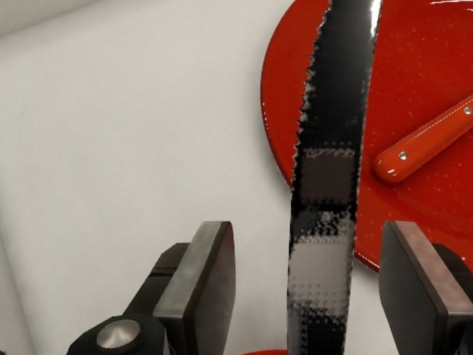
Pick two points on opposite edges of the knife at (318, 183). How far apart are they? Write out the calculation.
Actual span ≈ 1.6 cm
Opposite edges: (290, 181), (359, 188)
Apparent span = √((359 - 290)² + (188 - 181)²) = 69 px
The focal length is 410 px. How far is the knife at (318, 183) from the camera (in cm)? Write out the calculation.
Depth = focal length · actual span / apparent span = 410 · 1.6 / 69 = 9.5 cm
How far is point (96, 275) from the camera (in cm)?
20.5
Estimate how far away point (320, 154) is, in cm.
9.4
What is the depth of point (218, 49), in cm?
27.3
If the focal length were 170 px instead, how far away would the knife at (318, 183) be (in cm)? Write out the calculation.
Depth = focal length · actual span / apparent span = 170 · 1.6 / 69 = 3.9 cm
